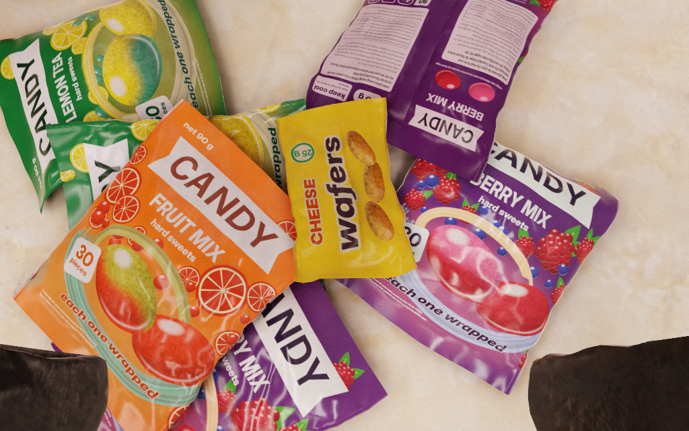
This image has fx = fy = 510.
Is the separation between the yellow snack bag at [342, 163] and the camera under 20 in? Yep
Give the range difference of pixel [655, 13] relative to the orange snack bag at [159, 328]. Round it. From the viewpoint, pixel [655, 13] is farther than the orange snack bag at [159, 328] by approximately 4 in.
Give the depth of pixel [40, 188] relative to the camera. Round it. From the lens, pixel [40, 188] is about 13 in away.
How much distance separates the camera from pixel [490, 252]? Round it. The distance from the camera to pixel [490, 252] is 12 in.
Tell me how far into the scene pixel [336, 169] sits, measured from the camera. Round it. The camera sees pixel [336, 169] at a depth of 12 in.
